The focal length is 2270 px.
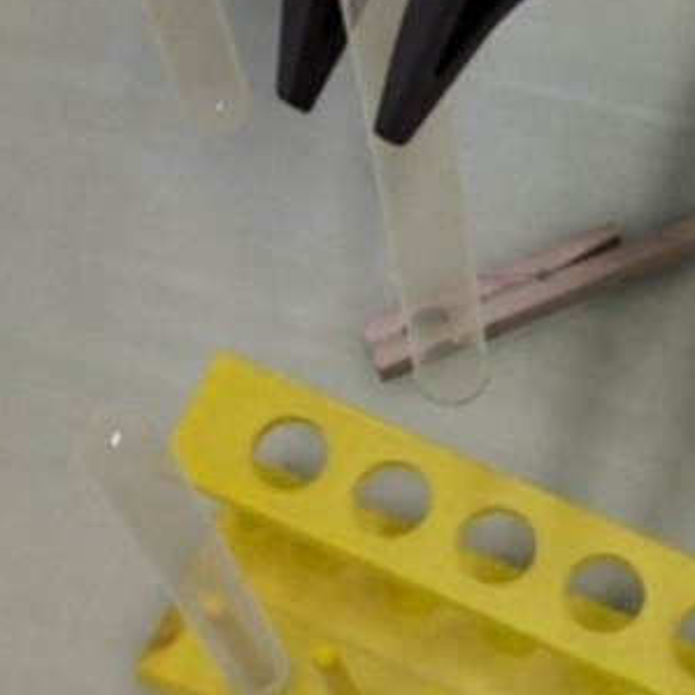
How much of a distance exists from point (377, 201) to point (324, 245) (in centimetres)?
2.4

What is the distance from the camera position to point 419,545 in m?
0.624

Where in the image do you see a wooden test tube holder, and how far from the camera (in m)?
(575, 280), 0.735 m

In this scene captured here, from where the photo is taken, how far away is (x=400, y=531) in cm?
70.6

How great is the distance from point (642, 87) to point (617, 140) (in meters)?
0.022

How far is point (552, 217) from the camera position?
75.8cm

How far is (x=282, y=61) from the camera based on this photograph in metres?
0.438

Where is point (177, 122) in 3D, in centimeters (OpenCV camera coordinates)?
(-5.9, -7.8, 79.2)

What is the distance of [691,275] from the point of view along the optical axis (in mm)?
743

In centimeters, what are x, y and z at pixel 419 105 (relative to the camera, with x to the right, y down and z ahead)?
(1.4, -4.7, 44.0)

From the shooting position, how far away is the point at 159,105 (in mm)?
796

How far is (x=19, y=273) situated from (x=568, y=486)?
20.3 cm

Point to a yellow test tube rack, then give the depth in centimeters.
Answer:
(454, 649), 68.9 centimeters

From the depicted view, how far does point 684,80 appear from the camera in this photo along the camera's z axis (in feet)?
2.532

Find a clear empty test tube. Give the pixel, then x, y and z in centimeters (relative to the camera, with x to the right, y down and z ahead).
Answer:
(442, 347), at (2.4, 0.0, 56.4)

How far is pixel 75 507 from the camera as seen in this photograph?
741mm
